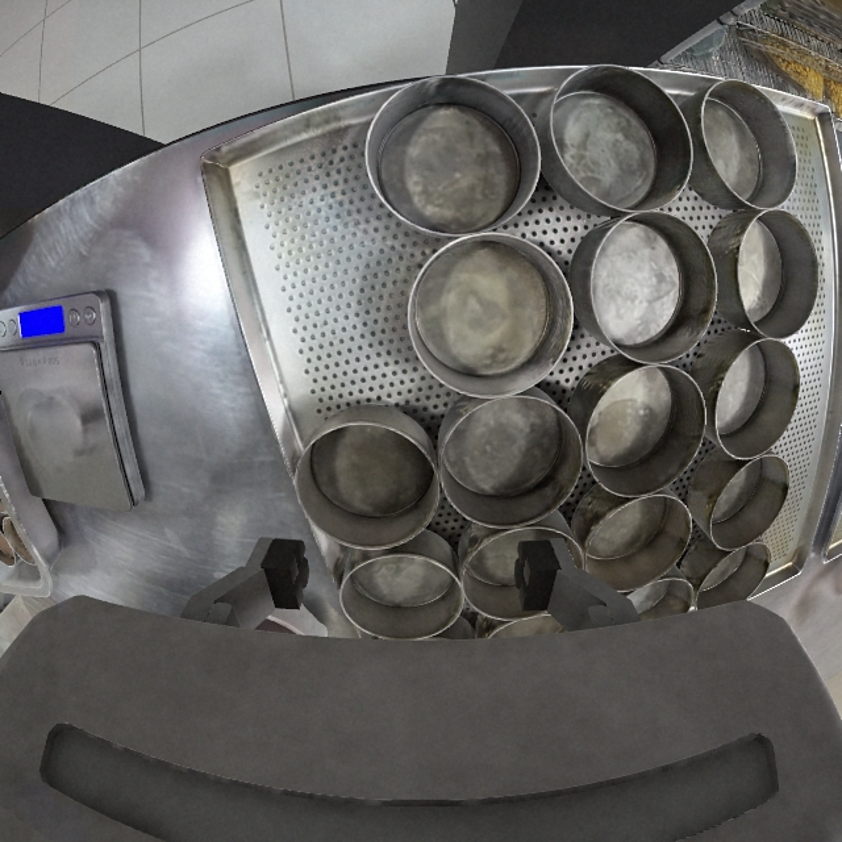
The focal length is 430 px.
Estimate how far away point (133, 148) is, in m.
0.453
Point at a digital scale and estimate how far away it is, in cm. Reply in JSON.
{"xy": [65, 390], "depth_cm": 18.0}
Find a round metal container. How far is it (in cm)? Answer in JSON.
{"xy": [505, 344], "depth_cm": 18.9}
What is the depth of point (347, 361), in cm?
19.2
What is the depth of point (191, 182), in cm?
16.2
